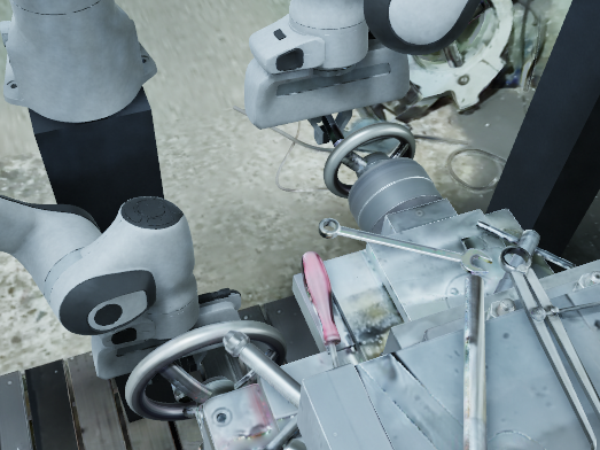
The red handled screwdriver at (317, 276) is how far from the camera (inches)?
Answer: 28.0
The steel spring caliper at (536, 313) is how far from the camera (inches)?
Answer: 20.1
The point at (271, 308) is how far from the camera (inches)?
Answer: 67.3
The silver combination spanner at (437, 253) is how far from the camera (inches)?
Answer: 29.1
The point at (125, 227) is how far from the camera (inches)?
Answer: 31.5
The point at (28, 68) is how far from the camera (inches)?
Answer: 32.3
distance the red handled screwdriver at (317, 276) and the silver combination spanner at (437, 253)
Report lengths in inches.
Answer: 5.1
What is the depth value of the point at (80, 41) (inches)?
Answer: 31.1
